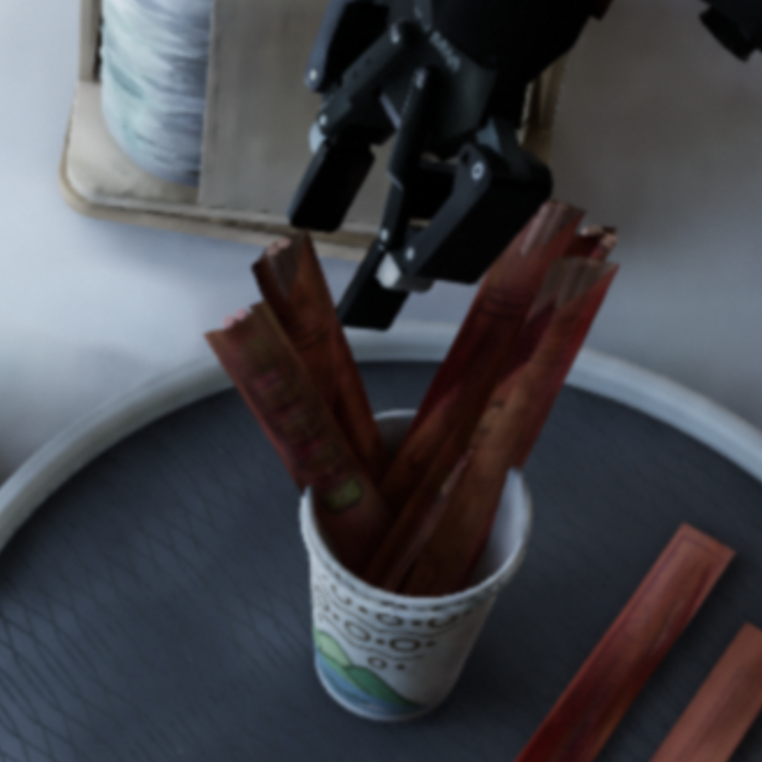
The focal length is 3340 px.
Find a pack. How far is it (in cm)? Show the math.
Position in the image: (610, 686)
Endpoints: (577, 672), (628, 708)
Size in the image = √((628 − 577)² + (708 − 672)²) = 62 px
Physical size ≈ 2.6 cm
Depth = focal length × physical size ÷ size in the image = 3340 × 2.6 ÷ 62 = 140.1 cm
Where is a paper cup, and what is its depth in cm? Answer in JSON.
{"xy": [515, 489], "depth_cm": 129.2}
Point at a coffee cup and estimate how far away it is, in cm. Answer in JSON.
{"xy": [387, 668], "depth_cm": 131.6}
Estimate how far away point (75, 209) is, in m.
1.522
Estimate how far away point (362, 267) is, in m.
1.184
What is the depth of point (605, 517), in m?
1.427
